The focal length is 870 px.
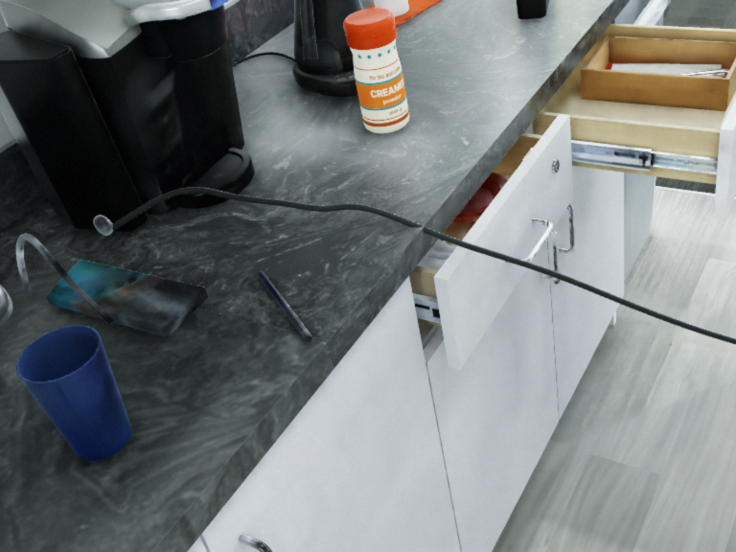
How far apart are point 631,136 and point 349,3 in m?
0.500

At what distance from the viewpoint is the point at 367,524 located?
44.62 inches

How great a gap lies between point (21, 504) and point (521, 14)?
117.3 centimetres

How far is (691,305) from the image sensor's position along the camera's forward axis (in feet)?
7.057

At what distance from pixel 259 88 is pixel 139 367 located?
0.705 m

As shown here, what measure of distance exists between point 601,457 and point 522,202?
80.4cm

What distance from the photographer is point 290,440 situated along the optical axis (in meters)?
0.938

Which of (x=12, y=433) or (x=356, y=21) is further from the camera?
(x=356, y=21)

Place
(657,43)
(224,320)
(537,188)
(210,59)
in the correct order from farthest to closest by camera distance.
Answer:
(657,43) → (537,188) → (210,59) → (224,320)

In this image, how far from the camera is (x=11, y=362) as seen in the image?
101.7cm

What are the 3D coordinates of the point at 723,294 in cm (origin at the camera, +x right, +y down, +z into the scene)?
(89.5, 4.7, 216.1)

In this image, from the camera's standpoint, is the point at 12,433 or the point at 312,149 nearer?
the point at 12,433

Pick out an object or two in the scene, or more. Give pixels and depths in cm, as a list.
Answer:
- creamer bottle (376,64): 124.0 cm
- wooden box (601,82): 156.2 cm
- blue cup (86,378): 80.1 cm

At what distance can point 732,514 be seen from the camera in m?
1.662

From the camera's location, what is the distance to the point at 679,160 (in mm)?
1341

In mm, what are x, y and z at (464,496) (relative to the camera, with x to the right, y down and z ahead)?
(158, 362, 1417)

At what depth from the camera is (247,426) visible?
864 millimetres

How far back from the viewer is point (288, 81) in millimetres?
1525
